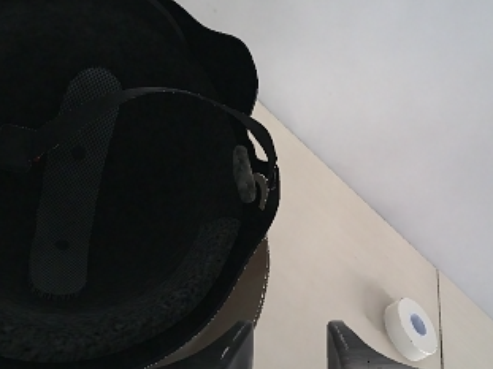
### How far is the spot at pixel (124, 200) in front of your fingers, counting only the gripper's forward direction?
17.9 centimetres.

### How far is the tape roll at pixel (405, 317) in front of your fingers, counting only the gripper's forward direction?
33.7 centimetres.

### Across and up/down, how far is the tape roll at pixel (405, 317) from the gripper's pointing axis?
Right by 13.6 centimetres, then down by 13.3 centimetres.

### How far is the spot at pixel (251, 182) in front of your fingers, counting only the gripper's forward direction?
10.3 centimetres.

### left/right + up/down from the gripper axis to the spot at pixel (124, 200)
Left by 14.7 centimetres, then up by 3.7 centimetres.

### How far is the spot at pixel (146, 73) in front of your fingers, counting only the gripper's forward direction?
18.0 centimetres.

